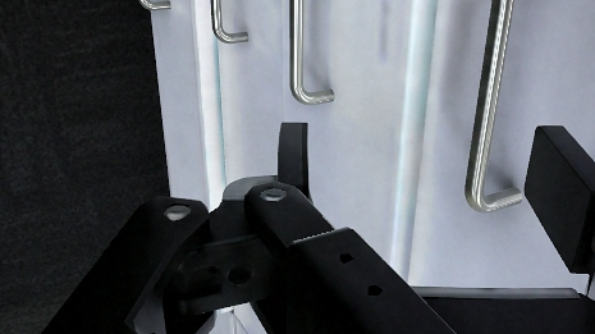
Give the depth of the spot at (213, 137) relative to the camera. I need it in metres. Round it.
~0.60 m
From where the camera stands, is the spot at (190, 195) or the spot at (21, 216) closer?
The spot at (190, 195)
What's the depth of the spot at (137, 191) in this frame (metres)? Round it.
~0.88 m
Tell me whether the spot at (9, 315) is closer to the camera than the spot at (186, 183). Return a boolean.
False
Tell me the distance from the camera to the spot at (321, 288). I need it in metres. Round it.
~0.09 m
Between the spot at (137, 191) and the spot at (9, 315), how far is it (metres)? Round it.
~0.24 m
